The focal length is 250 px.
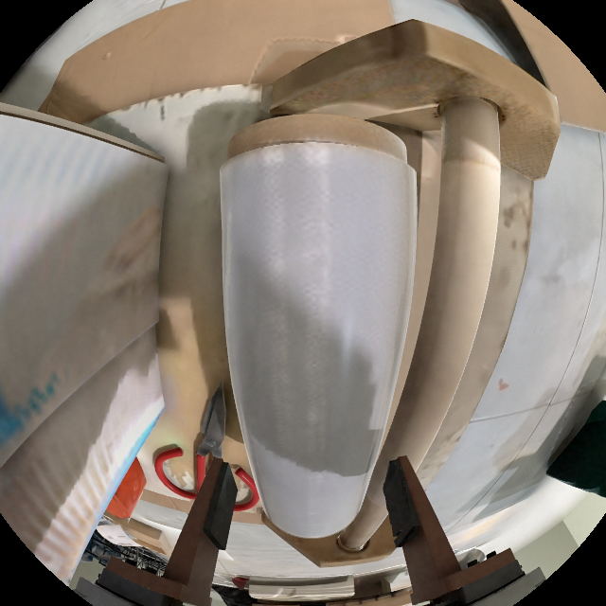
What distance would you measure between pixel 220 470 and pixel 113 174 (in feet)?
0.442

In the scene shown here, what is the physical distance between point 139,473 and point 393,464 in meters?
0.280

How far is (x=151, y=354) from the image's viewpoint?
0.150 metres

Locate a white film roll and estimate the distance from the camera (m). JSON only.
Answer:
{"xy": [332, 256], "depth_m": 0.063}

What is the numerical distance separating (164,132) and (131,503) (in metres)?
0.346

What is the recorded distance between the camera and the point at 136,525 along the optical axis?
30.4 cm

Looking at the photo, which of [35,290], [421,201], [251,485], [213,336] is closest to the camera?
[35,290]

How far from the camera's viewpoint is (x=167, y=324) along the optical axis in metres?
0.153

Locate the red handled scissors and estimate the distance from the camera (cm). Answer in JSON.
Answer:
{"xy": [213, 432], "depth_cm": 17.3}

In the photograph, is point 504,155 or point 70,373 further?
point 504,155

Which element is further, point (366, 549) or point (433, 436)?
point (366, 549)

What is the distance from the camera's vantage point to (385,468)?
13.4 cm

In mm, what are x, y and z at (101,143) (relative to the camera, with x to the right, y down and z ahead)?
(-80, -63, 64)

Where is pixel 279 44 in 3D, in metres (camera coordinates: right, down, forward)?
(-0.016, -0.179, 0.110)

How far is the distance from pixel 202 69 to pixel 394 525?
0.286m

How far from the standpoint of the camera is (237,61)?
114mm

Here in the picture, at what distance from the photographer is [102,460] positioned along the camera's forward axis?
0.088 m

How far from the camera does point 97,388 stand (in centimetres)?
9.2

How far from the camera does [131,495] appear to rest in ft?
0.570
